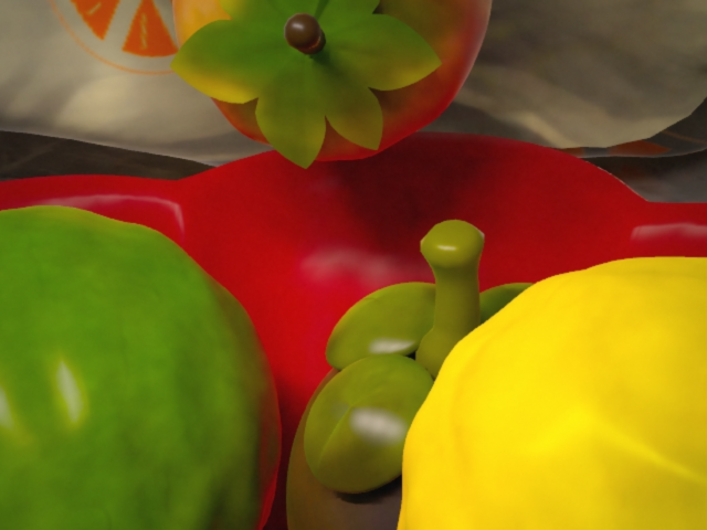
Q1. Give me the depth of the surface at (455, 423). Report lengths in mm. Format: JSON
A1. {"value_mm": 233}

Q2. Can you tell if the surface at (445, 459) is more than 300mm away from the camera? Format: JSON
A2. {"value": false}

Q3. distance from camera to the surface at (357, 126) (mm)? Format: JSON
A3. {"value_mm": 323}

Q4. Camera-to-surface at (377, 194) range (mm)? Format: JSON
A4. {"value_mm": 372}

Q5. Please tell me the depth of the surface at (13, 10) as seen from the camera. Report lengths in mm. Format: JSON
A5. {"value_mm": 433}

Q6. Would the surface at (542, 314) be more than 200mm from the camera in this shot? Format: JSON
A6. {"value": true}

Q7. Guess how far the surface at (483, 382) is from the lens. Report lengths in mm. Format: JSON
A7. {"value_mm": 233}

